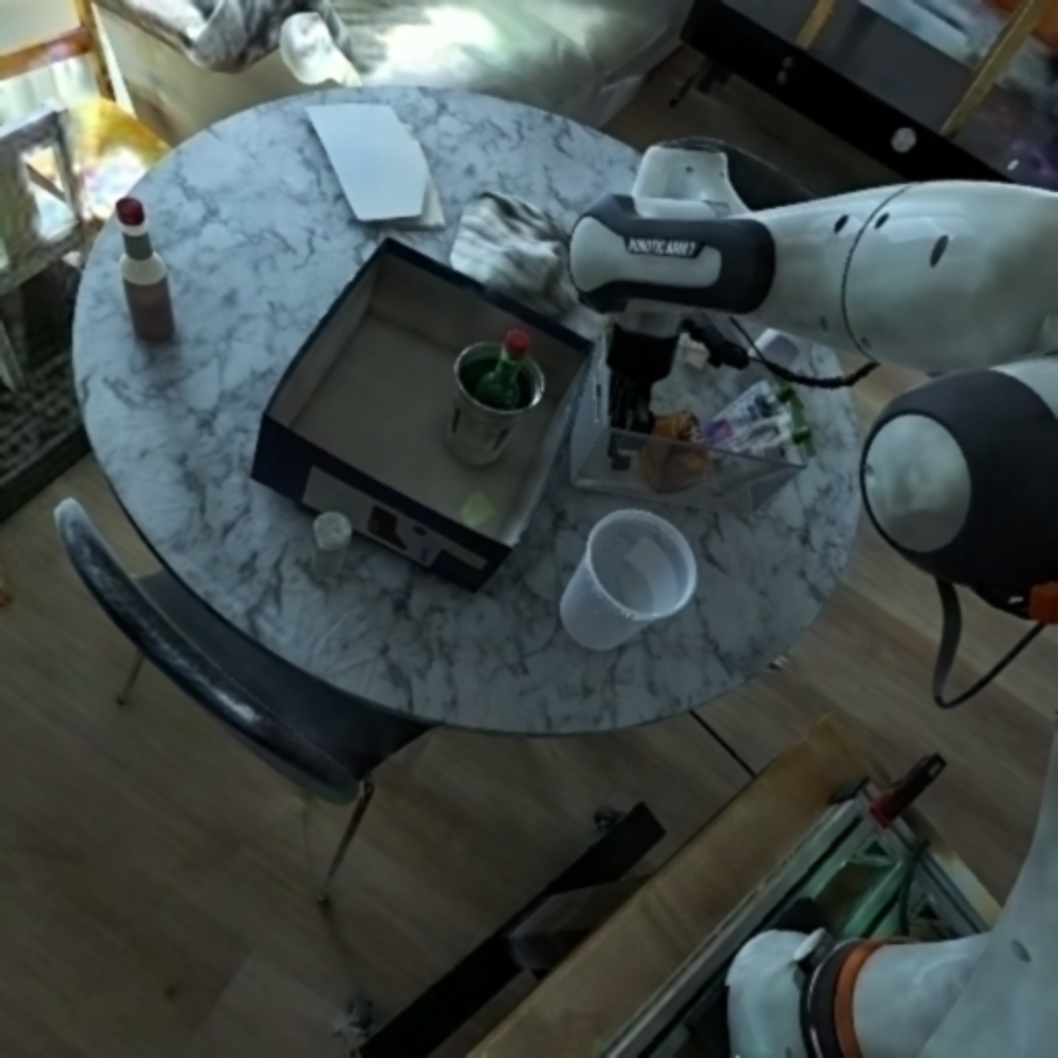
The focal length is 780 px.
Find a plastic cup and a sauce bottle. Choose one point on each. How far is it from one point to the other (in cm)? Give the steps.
Plastic cup: pixel (647, 587), depth ~ 84.9 cm
Sauce bottle: pixel (151, 302), depth ~ 82.4 cm
Offset in the image plane ~ 61.3 cm
Depth offset = 84.9 - 82.4 = 2.5 cm
Distance = sqrt(offset in the image plane**2 + depth offset**2) = sqrt(61.3**2 + 2.5**2) = 61.4 cm
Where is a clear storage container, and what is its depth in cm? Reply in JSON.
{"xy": [604, 451], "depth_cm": 87.8}
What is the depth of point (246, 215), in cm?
100.8
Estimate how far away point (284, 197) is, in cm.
104.2
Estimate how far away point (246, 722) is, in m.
0.67
